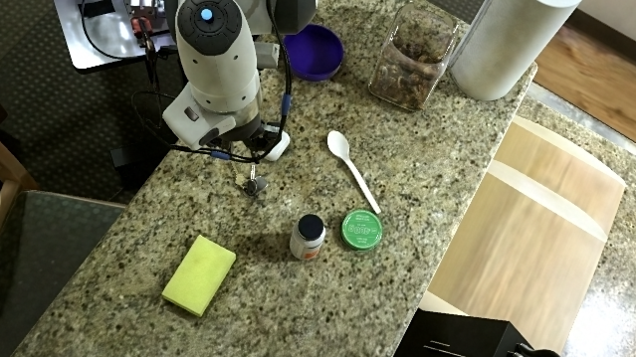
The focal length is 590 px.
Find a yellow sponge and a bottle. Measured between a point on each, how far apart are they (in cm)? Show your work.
Yellow sponge: pixel (191, 276), depth ≈ 93.2 cm
Bottle: pixel (304, 246), depth ≈ 92.1 cm
Difference in the image plane ≈ 18.4 cm
Depth difference = 93.2 − 92.1 = 1.1 cm
Total distance = √(difference in the image plane² + depth difference²) = √(18.4² + 1.1²) = 18.4 cm
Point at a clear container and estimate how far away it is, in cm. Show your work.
Location: (403, 62)
Edge pixels: (384, 40), (447, 65)
Size in pixels = √((447 − 384)² + (65 − 40)²) = 68 px
Real size ≈ 11.5 cm
Depth = focal length × real size ÷ size in pixels = 590 × 11.5 ÷ 68 = 99.8 cm
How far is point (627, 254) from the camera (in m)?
1.222
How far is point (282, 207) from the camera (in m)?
1.020
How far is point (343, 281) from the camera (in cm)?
99.2
